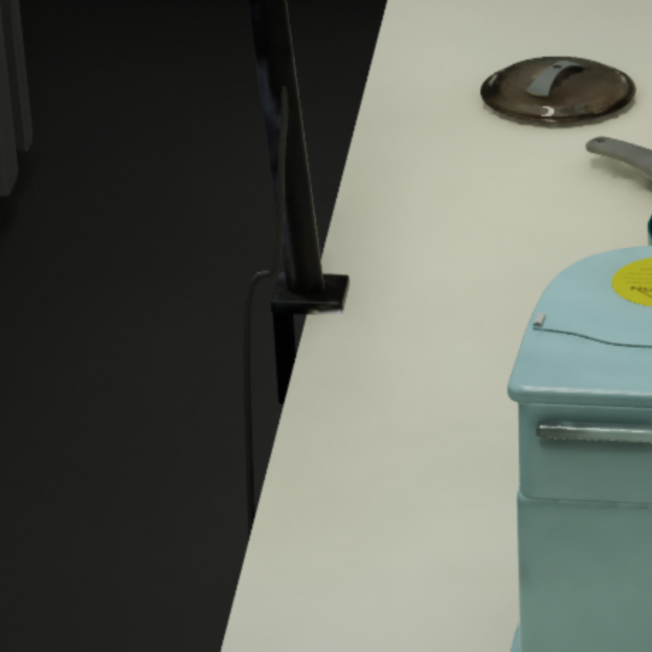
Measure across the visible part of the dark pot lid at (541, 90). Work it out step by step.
Physical size ≈ 11.5 cm
Edges: (480, 90), (636, 90)
Apparent size = 636 − 480 = 156 px
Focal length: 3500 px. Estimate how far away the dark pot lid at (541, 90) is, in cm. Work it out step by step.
Depth = focal length × physical size / apparent size = 3500 × 11.5 / 156 = 258.0 cm
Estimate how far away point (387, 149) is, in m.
2.510
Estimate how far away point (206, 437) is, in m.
3.705
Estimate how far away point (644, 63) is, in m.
2.637
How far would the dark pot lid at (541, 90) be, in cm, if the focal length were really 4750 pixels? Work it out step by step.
Depth = focal length × physical size / apparent size = 4750 × 11.5 / 156 = 350.2 cm
